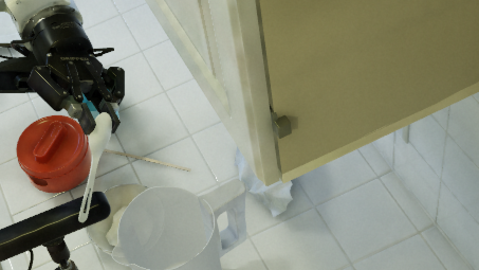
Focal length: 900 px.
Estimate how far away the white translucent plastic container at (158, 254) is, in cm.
120.3
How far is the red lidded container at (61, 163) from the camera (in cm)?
154.3
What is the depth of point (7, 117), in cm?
162.3
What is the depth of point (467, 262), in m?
1.278
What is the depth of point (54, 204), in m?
1.482
